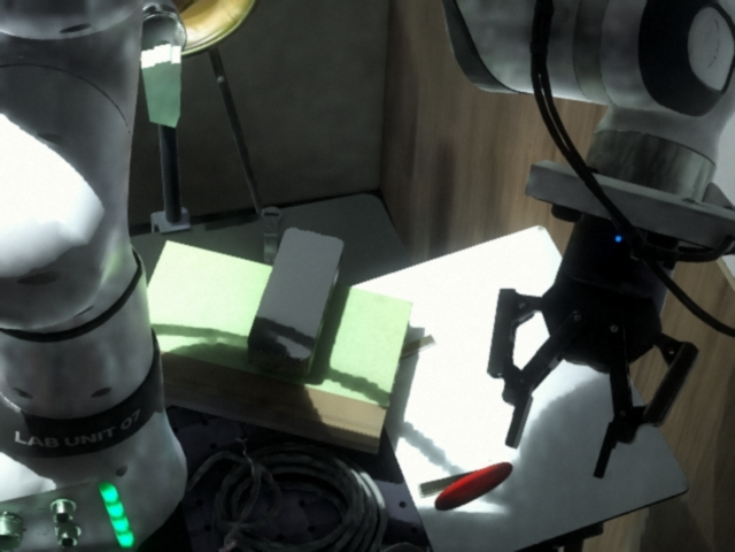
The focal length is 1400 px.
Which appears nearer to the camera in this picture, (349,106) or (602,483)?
(602,483)

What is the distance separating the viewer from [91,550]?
1.004 m

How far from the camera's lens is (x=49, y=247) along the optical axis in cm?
72.4

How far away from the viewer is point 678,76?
868 mm

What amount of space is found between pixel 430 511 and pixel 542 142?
0.782 meters

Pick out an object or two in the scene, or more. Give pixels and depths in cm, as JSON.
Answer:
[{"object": "dark grey cable coil", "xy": [314, 455], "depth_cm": 112.8}]

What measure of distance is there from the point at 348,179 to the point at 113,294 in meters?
1.831

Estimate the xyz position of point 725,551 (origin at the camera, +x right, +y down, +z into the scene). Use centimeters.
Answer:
(36.2, 27.8, 141.2)

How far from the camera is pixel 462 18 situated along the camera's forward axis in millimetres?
921

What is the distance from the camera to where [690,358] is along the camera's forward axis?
927 millimetres

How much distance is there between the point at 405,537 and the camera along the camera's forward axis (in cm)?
108.6

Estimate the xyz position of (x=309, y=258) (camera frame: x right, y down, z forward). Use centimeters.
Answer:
(-4.8, -1.5, 115.2)

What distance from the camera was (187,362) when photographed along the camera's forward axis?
111.1cm

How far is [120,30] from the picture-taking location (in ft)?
2.567

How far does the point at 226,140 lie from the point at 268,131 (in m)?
0.076

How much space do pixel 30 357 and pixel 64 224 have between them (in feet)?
0.580

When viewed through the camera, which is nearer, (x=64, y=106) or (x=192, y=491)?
(x=64, y=106)

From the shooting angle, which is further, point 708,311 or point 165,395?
point 708,311
